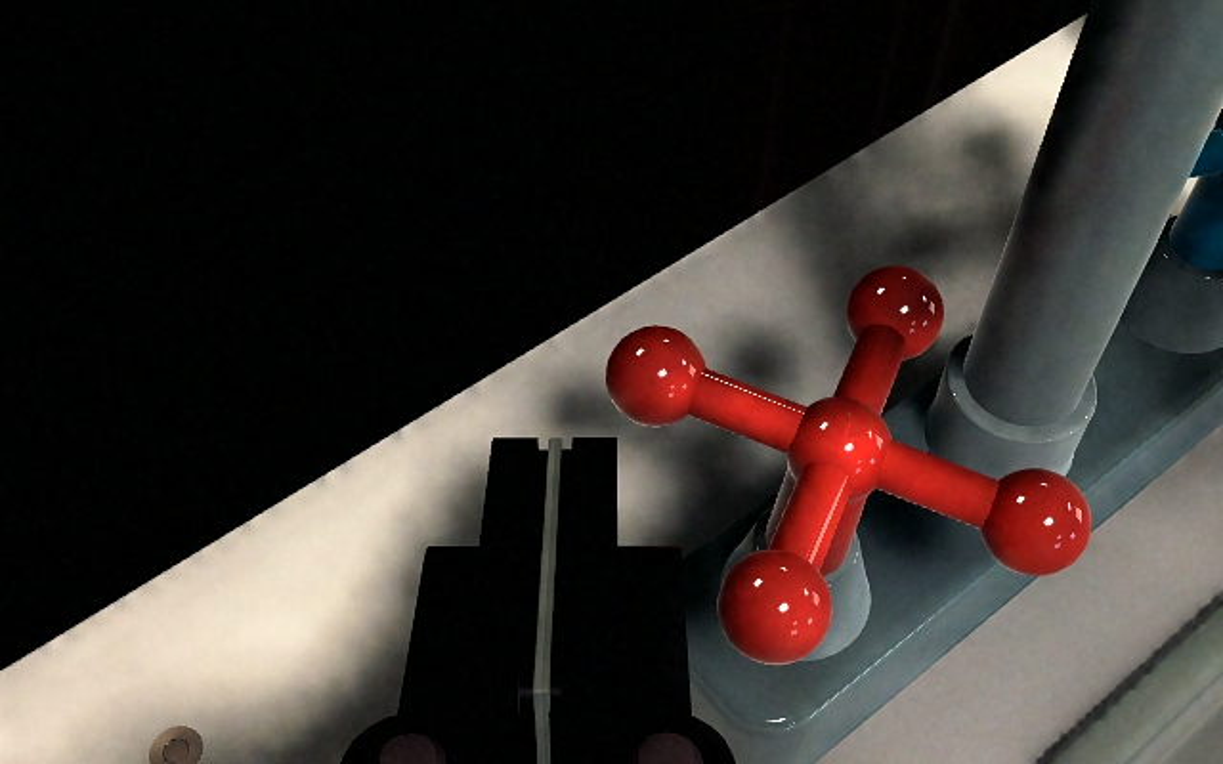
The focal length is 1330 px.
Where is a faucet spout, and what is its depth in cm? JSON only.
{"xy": [1067, 226], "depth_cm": 16.2}
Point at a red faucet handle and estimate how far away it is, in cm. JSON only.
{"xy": [776, 593], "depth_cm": 14.4}
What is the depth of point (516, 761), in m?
0.12
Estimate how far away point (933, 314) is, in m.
0.17
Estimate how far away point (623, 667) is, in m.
0.13
